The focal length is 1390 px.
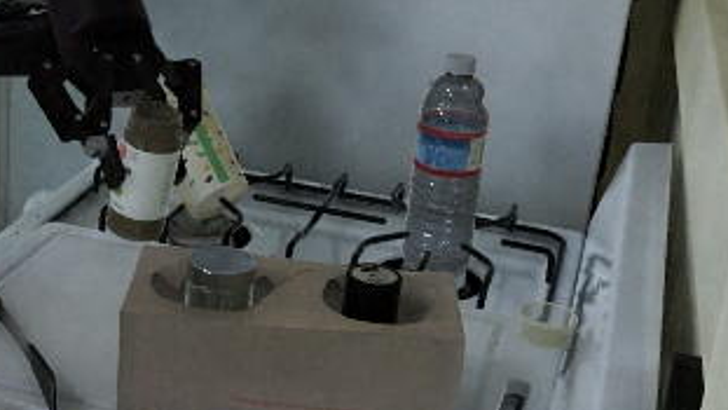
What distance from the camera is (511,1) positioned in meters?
1.385

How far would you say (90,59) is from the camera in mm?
1061

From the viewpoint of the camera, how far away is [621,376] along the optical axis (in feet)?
2.887

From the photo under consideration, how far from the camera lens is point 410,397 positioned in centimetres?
87.7

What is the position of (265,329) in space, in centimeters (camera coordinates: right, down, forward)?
(-6.1, 7.7, 85.6)

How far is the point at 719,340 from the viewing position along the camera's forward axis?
24.95 inches

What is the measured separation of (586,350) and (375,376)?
186 mm

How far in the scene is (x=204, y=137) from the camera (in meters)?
1.286

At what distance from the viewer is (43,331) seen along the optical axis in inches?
38.44

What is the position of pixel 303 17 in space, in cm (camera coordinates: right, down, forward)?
(-6.3, -19.2, 143.1)

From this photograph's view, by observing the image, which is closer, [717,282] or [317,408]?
[717,282]

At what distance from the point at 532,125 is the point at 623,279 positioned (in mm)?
421

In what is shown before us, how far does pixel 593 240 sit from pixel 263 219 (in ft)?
1.101

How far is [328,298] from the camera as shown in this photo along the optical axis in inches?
37.98

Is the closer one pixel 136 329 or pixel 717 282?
pixel 717 282

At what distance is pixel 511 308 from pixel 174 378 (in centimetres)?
46.9
